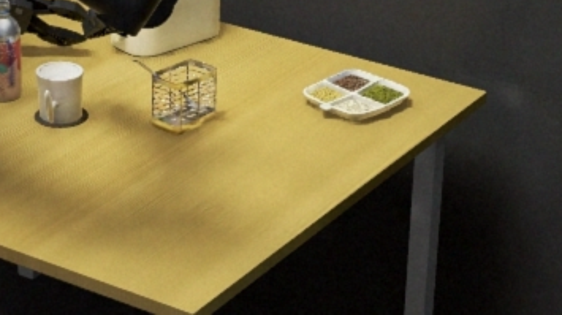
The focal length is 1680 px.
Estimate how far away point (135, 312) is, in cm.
389.5
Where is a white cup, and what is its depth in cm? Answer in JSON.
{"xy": [64, 105], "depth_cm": 309.4}
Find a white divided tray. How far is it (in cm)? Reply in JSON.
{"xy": [333, 95], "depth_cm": 323.5}
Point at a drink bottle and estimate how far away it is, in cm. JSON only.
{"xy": [2, 29], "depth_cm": 314.0}
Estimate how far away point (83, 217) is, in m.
2.788
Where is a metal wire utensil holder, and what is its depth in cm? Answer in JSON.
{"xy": [168, 119], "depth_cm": 314.3}
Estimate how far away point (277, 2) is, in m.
3.641
